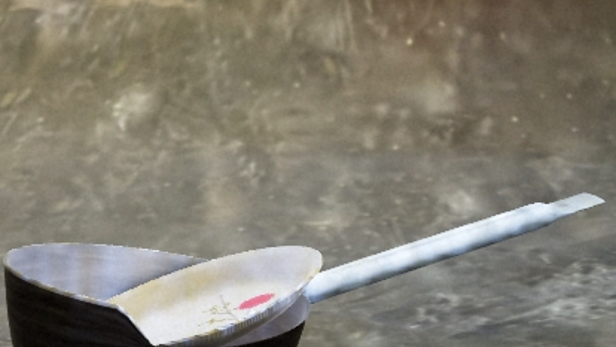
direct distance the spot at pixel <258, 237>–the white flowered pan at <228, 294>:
1 foot
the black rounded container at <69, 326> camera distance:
9 feet
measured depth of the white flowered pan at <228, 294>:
9 feet
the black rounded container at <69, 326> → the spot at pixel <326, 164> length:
2 feet
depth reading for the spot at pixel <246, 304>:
9 feet
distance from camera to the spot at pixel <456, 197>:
11 feet
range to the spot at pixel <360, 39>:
12 feet
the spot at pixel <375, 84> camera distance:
12 feet
